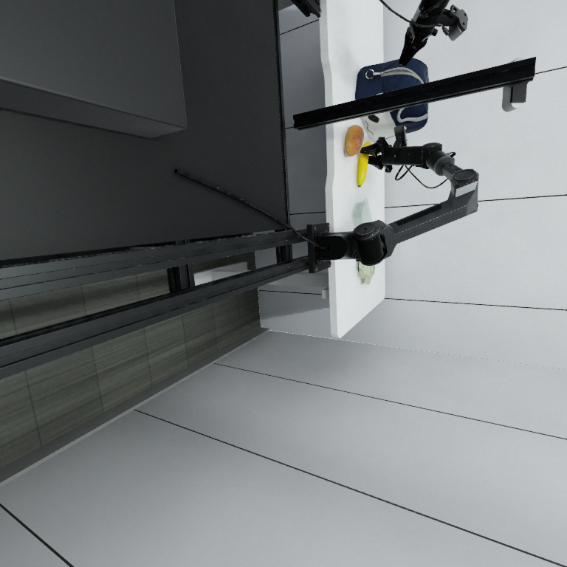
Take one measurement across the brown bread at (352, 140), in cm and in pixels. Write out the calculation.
Physical size ≈ 10.7 cm
Edges: (349, 156), (357, 124)
Size in the image = √((357 - 349)² + (156 - 124)²) = 33 px
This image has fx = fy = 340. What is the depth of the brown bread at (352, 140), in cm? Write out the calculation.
Depth = focal length · physical size / size in the image = 340 · 10.7 / 33 = 110.2 cm
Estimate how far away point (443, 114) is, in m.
1.35
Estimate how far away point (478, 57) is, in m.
1.26
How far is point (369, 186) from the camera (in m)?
1.31
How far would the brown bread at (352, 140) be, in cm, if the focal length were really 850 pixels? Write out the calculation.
Depth = focal length · physical size / size in the image = 850 · 10.7 / 33 = 275.6 cm
